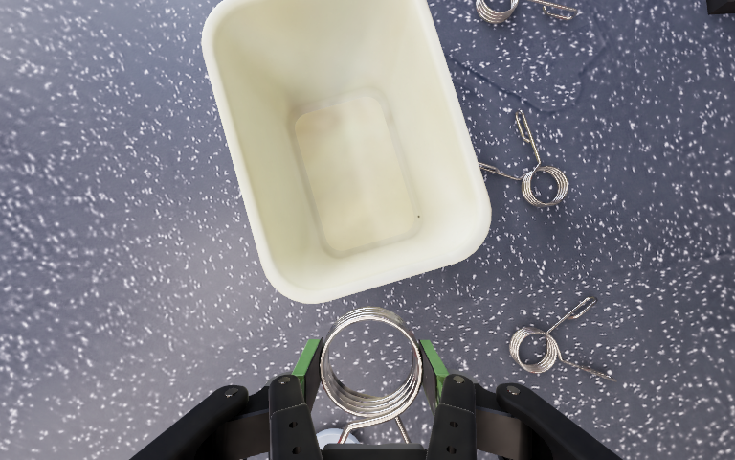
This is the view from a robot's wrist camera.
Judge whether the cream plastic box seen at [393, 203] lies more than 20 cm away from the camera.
Yes.
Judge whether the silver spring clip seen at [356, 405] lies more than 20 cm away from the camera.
No.
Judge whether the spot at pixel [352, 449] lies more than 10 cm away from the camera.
No.
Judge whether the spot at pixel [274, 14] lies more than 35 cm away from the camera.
No.
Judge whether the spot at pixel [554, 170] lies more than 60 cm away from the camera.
No.
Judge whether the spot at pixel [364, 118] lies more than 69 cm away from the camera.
No.
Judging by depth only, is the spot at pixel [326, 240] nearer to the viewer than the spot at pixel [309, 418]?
No.
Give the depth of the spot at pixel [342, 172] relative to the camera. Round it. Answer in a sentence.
I'd say 35 cm.
